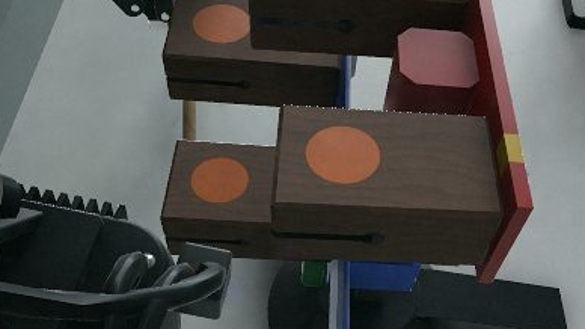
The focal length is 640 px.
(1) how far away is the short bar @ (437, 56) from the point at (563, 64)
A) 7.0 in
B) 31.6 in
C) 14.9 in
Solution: C
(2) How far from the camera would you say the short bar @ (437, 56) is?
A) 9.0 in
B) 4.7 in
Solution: A
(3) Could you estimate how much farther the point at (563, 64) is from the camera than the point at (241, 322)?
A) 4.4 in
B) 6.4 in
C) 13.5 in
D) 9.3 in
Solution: B
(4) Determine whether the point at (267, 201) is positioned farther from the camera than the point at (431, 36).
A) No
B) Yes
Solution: B
